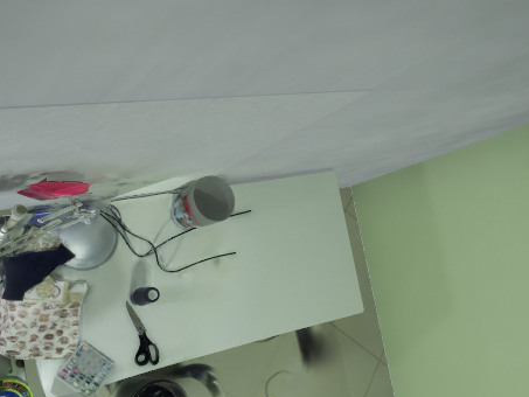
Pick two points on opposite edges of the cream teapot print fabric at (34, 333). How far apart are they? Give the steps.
Actual size ≈ 16.6 cm
Edges: (28, 359), (43, 299)
Size in pixels = √((43 - 28)² + (359 - 299)²) = 62 px
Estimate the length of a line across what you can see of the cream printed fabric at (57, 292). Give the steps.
Actual size ≈ 15.2 cm
Edges: (26, 289), (83, 295)
Size in pixels = √((83 - 26)² + (295 - 289)²) = 57 px
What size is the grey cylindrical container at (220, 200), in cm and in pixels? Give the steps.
Actual size ≈ 19.9 cm
Edges: (173, 212), (232, 192)
Size in pixels = √((232 - 173)² + (212 - 192)²) = 62 px
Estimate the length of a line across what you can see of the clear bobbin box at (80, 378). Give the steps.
Actual size ≈ 12.1 cm
Edges: (63, 365), (97, 390)
Size in pixels = √((97 - 63)² + (390 - 365)²) = 42 px
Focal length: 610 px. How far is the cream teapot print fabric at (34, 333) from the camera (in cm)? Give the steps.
Distance = focal length × actual size / size in pixels = 610 × 16.6 / 62 = 163.3 cm
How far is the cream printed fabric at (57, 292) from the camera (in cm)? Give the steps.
Distance = focal length × actual size / size in pixels = 610 × 15.2 / 57 = 162.7 cm
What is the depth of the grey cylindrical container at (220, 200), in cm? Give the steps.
Distance = focal length × actual size / size in pixels = 610 × 19.9 / 62 = 195.8 cm
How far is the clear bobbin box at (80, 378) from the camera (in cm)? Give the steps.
Distance = focal length × actual size / size in pixels = 610 × 12.1 / 42 = 175.7 cm
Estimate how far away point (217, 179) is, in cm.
188.2
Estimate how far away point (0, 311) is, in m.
1.663
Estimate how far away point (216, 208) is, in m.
1.971
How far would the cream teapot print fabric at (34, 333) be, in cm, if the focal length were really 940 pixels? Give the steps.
Distance = focal length × actual size / size in pixels = 940 × 16.6 / 62 = 251.7 cm
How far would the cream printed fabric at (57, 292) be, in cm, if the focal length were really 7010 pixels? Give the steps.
Distance = focal length × actual size / size in pixels = 7010 × 15.2 / 57 = 1869.3 cm
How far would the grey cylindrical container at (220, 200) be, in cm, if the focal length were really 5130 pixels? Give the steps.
Distance = focal length × actual size / size in pixels = 5130 × 19.9 / 62 = 1646.6 cm
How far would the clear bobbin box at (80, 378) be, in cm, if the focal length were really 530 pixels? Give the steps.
Distance = focal length × actual size / size in pixels = 530 × 12.1 / 42 = 152.7 cm
